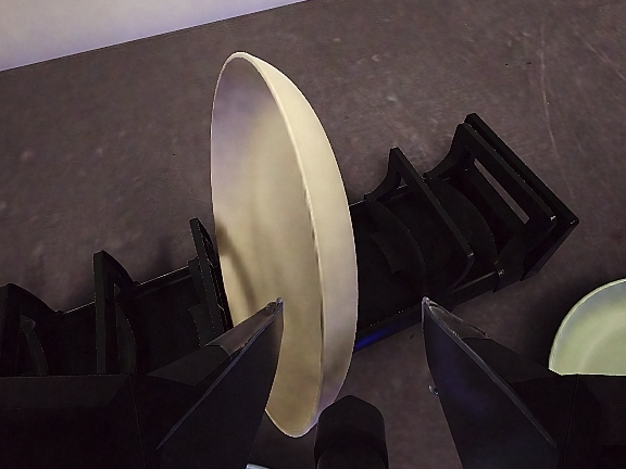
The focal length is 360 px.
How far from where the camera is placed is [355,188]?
13.41 inches

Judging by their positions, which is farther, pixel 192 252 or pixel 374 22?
pixel 374 22

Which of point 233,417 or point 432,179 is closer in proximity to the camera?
point 233,417

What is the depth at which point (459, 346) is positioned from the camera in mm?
91

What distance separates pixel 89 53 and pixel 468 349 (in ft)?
2.068

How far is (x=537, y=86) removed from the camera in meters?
0.379

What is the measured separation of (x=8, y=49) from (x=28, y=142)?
0.187 metres

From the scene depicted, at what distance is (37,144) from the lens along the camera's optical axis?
435mm

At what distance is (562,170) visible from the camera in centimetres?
31.6

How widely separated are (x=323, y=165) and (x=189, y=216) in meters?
0.255

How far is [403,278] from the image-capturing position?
27.9 cm

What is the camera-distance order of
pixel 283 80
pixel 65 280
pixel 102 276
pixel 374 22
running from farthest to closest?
pixel 374 22 → pixel 65 280 → pixel 102 276 → pixel 283 80

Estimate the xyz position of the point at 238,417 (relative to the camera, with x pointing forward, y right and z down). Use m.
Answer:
(0.094, -0.017, 0.044)

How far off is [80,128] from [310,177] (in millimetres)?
429

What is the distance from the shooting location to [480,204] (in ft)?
0.932

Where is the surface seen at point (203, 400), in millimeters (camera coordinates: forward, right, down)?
(77, -21, 32)

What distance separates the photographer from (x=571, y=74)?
381 mm
